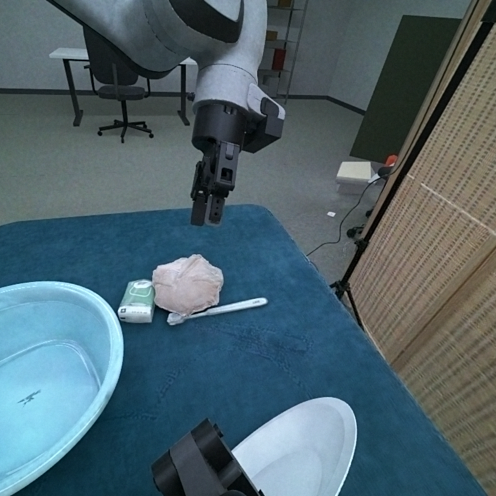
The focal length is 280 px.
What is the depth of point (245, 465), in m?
0.285
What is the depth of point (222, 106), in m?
0.370
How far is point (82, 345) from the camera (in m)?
0.435
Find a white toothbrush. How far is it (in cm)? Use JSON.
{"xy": [173, 318], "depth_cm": 47.1}
